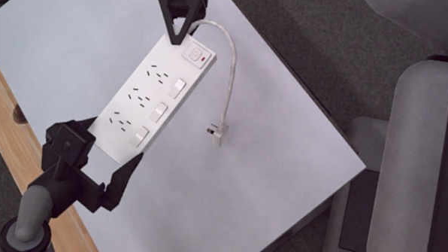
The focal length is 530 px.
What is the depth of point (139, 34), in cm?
112.3
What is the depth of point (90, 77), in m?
1.123
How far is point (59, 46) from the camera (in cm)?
116.9
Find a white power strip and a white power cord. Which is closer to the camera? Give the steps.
White power strip: at (161, 72), depth: about 79.3 cm
White power cord: at (222, 137), depth: about 92.9 cm
Comparison: 79.3 < 92.9
Answer: white power strip
